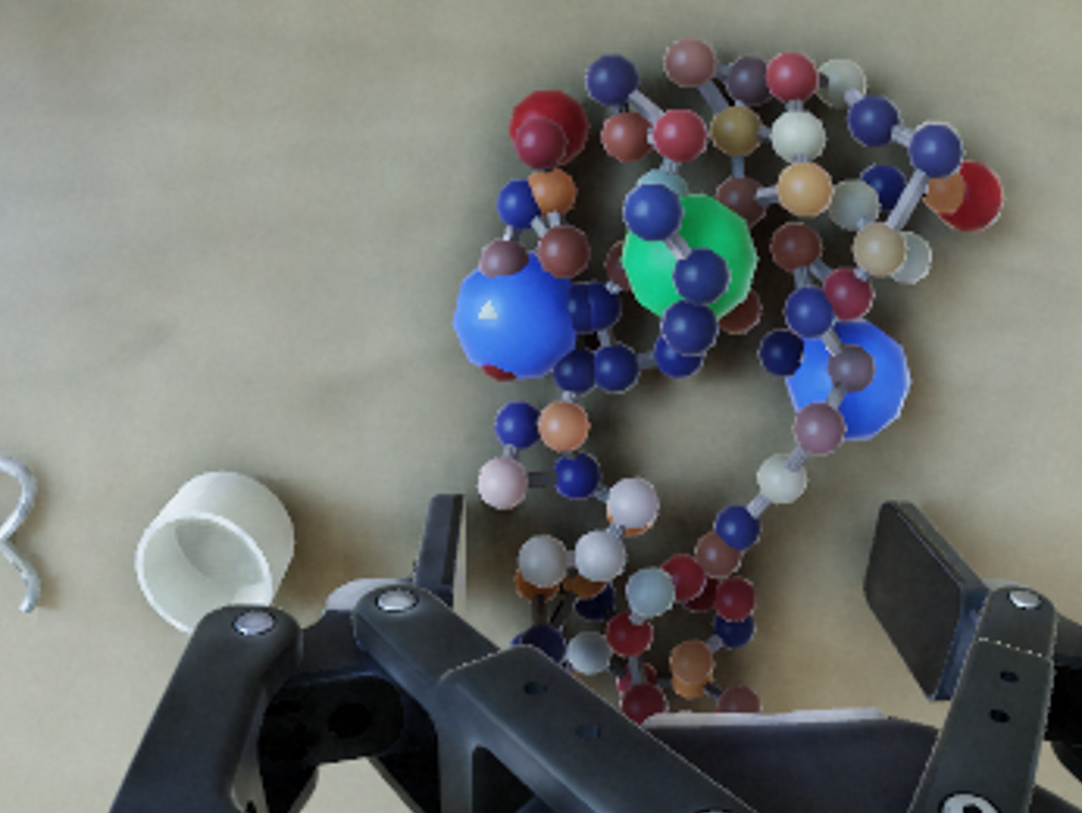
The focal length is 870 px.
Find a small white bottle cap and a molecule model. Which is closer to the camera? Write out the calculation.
Small white bottle cap: pixel (198, 551), depth ≈ 16.3 cm
Molecule model: pixel (708, 257), depth ≈ 12.0 cm
Compare the depths: 12.0 < 16.3
Closer to the camera: molecule model
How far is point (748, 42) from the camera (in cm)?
13.2
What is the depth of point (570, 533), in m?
0.166
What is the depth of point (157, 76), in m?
0.130
